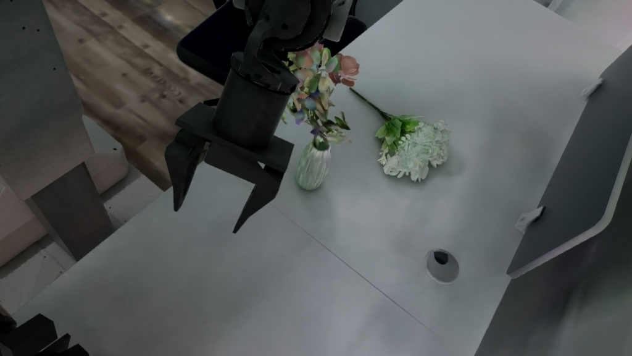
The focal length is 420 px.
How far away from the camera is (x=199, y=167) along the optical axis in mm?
821

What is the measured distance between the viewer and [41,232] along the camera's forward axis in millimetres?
1175

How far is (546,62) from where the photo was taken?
123.7cm

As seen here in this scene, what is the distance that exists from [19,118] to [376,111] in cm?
69.8

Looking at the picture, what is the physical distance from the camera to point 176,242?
2.401 feet

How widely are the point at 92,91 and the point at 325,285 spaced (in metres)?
1.51

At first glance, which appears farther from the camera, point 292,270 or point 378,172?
point 378,172

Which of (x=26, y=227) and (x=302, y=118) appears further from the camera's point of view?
(x=26, y=227)

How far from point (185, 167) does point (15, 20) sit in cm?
41.9

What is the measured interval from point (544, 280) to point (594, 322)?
30.4cm

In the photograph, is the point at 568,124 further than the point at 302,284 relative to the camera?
Yes

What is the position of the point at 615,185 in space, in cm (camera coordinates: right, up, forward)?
(45.9, -1.2, 65.0)

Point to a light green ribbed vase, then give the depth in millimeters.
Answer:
(308, 179), 803 millimeters

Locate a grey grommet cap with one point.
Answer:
(448, 272)

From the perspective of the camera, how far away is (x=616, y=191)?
0.64 m

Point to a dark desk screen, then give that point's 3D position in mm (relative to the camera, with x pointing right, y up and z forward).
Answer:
(600,169), at (499, 16, 742)

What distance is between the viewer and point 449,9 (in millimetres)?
1284

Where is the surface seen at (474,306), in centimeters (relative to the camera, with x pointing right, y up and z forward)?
(29.1, -23.6, 77.9)

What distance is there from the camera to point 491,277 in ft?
2.69

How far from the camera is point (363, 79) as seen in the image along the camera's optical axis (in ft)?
3.43
